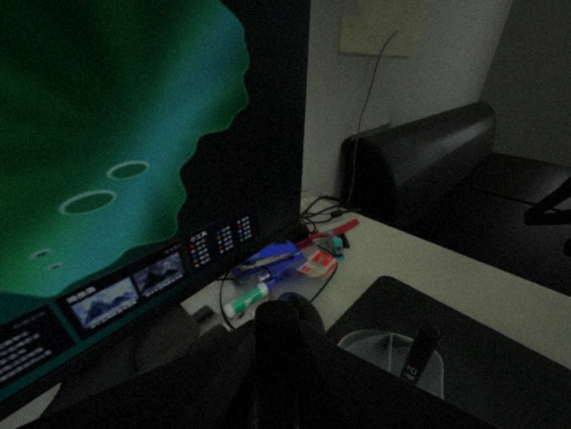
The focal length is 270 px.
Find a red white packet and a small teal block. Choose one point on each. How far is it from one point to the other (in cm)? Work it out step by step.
Red white packet: pixel (318, 265), depth ≈ 46.2 cm
Small teal block: pixel (335, 246), depth ≈ 49.8 cm
Gap in the image plane ≈ 4.7 cm
Depth gap = 49.8 - 46.2 = 3.6 cm
Straight-line distance = √(gap in the image plane² + depth gap²) = √(4.7² + 3.6²) = 5.9 cm
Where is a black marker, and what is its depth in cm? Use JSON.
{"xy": [423, 339], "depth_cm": 20.4}
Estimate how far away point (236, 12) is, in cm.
23.1
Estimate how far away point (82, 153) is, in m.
0.180
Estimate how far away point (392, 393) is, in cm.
3.6
